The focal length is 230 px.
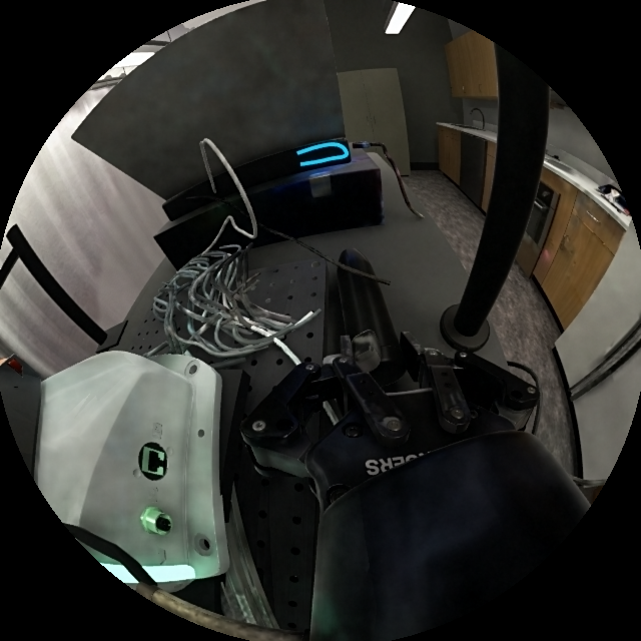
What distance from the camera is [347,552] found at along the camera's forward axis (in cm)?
2.6

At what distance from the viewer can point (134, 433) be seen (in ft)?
0.269

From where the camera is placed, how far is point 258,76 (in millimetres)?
140

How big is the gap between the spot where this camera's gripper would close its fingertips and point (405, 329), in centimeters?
5.1

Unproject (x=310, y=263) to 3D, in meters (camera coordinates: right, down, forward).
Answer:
(-0.011, -0.068, 0.266)

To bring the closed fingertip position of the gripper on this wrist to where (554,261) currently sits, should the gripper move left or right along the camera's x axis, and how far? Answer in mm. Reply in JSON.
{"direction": "right", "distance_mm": 1446}

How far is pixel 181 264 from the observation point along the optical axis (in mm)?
376

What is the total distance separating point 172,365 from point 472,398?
0.742 feet

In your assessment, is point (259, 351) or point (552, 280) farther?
point (552, 280)

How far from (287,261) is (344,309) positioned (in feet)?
0.508

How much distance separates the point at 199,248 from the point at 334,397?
362mm

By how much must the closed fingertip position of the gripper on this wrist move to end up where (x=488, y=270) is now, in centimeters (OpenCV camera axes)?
(6.6, -5.1, -5.5)

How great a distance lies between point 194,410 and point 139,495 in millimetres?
76

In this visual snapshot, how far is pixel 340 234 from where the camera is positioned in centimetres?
32.3

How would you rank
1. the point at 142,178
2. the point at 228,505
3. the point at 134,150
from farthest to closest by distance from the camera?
the point at 142,178 > the point at 134,150 > the point at 228,505

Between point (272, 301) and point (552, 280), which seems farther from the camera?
point (552, 280)

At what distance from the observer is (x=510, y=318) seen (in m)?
1.083

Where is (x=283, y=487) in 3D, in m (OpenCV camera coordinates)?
(-0.025, 0.115, 0.126)

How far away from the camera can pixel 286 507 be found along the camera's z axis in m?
0.116

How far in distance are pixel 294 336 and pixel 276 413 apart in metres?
0.124

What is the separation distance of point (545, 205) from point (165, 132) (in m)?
1.815

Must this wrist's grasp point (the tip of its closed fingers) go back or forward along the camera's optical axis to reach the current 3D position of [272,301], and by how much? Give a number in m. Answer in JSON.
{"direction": "forward", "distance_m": 0.070}

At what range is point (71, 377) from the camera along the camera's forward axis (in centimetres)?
6.9

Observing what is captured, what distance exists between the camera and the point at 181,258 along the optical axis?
1.196 feet

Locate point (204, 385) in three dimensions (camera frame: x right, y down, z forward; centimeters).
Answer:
(-8.6, 4.8, 14.8)

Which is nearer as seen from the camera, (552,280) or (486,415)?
(486,415)

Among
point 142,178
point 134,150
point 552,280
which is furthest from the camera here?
point 552,280
